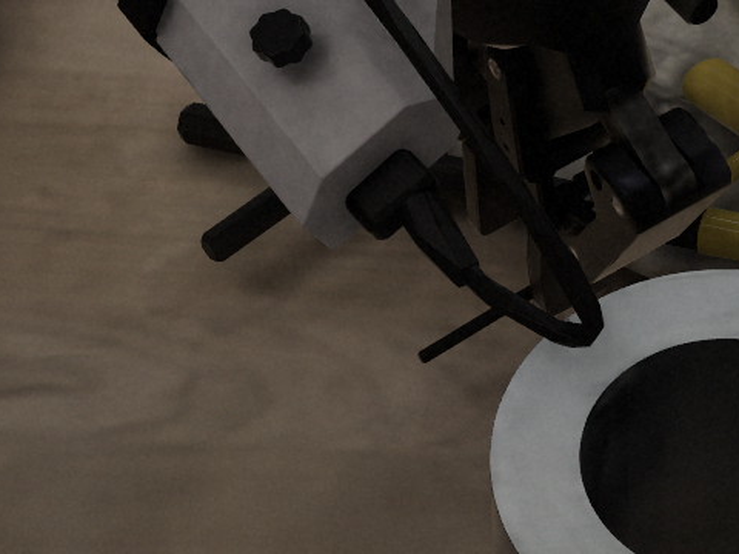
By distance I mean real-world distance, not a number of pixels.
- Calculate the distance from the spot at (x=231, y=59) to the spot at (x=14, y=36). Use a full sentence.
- In the real scene, the spot at (x=231, y=59) and the spot at (x=14, y=36) are separated by 29.9 cm, point to point.
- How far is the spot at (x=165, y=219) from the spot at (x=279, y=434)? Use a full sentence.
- The Euclidean distance from the spot at (x=165, y=219) to the spot at (x=279, y=434) measures 8.1 cm.
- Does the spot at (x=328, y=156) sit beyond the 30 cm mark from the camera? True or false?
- True.
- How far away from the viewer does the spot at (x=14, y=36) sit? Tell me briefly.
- The spot at (x=14, y=36) is at a depth of 106.3 cm.
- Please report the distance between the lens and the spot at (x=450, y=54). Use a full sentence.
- Seen from the camera, the spot at (x=450, y=54) lies at a depth of 77.8 cm.
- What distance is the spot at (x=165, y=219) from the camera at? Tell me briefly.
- The spot at (x=165, y=219) sits 101.7 cm from the camera.
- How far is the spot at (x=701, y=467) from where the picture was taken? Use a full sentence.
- The z-distance from the camera to the spot at (x=701, y=467) is 82.7 cm.
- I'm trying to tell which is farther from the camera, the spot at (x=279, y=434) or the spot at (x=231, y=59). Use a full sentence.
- Looking at the spot at (x=279, y=434) and the spot at (x=231, y=59), the one further back is the spot at (x=279, y=434).
